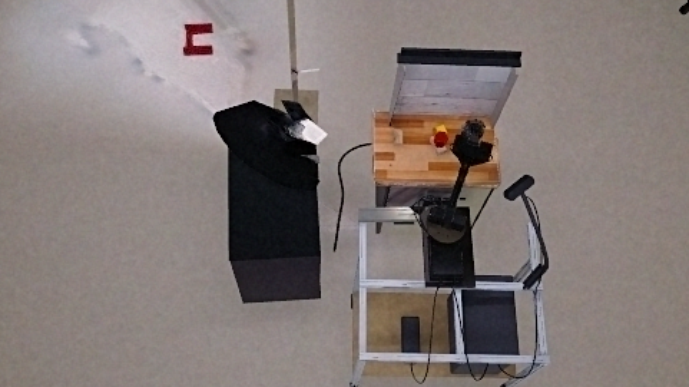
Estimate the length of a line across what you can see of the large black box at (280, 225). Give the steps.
Physical size ~ 28.0 cm
Edges: (227, 225), (319, 225)
Size in pixels = 319 - 227 = 92 px
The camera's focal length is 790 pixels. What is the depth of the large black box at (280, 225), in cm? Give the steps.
Distance = focal length * physical size / size in pixels = 790 * 28.0 / 92 = 240.4 cm
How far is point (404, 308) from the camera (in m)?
2.669
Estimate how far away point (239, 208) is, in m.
2.438
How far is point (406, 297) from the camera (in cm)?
268.6
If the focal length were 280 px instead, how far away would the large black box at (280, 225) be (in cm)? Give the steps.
Distance = focal length * physical size / size in pixels = 280 * 28.0 / 92 = 85.2 cm
